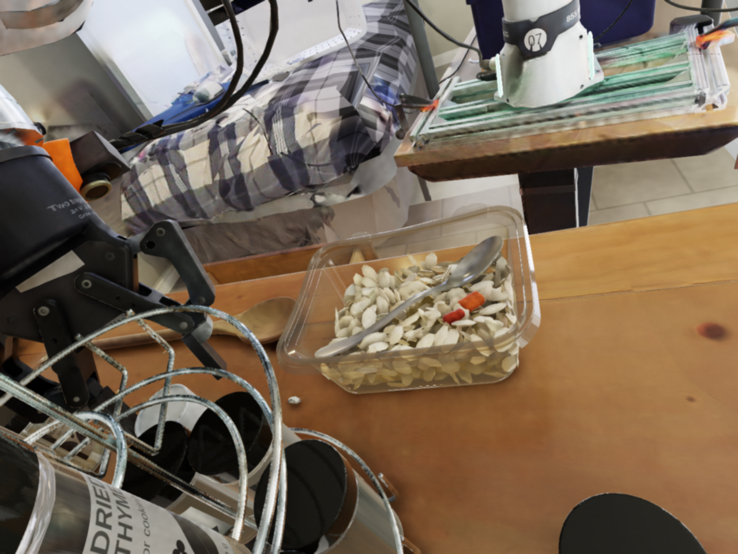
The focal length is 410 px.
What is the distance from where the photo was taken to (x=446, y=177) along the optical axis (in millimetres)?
896

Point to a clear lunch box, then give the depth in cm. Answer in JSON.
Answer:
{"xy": [494, 359], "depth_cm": 26.5}

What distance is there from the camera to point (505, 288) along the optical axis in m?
0.291

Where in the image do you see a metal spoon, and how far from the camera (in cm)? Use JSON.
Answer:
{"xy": [485, 257], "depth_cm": 32.4}

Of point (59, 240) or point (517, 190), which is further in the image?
point (517, 190)

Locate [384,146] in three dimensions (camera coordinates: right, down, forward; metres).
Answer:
(0.065, -0.529, 1.667)

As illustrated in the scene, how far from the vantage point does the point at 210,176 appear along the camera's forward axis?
1.858 metres

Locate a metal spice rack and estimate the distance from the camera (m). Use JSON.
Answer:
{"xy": [77, 419], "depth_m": 0.129}

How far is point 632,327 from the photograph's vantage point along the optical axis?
0.939ft

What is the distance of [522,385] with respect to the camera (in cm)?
28.5

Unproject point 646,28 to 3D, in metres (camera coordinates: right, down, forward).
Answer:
(0.586, -0.524, 0.864)

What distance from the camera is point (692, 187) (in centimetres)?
149.7

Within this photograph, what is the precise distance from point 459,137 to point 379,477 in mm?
737

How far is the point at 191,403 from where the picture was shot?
0.872ft

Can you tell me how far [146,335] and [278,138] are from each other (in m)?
1.424

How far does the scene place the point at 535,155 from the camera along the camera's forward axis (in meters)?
0.783

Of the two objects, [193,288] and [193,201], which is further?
[193,201]

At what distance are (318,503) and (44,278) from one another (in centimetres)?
19.8

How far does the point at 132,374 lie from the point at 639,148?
83.6 centimetres

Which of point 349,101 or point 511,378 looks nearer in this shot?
point 511,378
